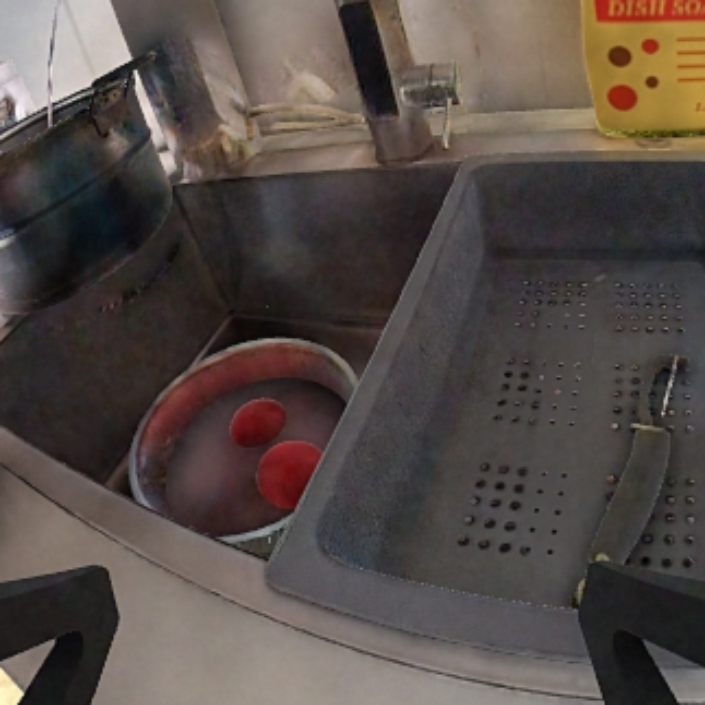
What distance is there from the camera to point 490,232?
0.438 metres

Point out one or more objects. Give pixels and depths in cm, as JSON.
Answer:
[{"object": "tap", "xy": [374, 57], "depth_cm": 37.4}, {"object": "utensil", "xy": [625, 503], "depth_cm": 24.2}]

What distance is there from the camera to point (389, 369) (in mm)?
272

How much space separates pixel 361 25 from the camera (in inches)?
13.99

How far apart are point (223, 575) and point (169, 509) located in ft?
0.840

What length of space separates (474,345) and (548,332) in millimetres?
58

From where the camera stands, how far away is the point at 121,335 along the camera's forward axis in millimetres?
549

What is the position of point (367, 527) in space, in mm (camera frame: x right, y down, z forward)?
(8, 92, 261)

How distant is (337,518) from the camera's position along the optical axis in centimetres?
23.1

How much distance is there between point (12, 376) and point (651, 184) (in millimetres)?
604

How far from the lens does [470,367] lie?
368mm

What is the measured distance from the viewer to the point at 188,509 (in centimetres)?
43.7

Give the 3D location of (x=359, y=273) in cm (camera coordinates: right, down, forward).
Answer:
(0.7, -8.8, 56.9)

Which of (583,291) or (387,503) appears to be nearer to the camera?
(387,503)

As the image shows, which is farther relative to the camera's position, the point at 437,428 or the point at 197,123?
the point at 197,123

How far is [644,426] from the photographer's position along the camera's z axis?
26.9 centimetres

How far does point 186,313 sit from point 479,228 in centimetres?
39.3

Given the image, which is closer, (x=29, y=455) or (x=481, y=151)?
(x=29, y=455)
